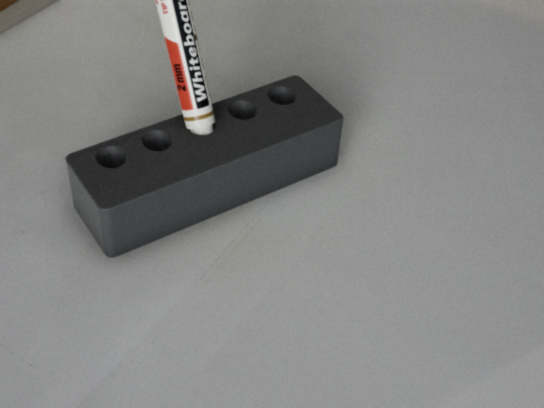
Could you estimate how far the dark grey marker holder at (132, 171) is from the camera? 40.5 centimeters or so.
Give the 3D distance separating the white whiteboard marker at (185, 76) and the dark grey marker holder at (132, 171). Around 5.7 centimeters, point to point.
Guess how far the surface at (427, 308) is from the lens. The surface at (427, 308) sits about 39.4 centimeters away.
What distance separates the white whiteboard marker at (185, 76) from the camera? 41.7 centimeters, roughly.
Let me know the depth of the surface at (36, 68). 52.3 centimeters.
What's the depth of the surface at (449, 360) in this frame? 37.3 centimeters or so.
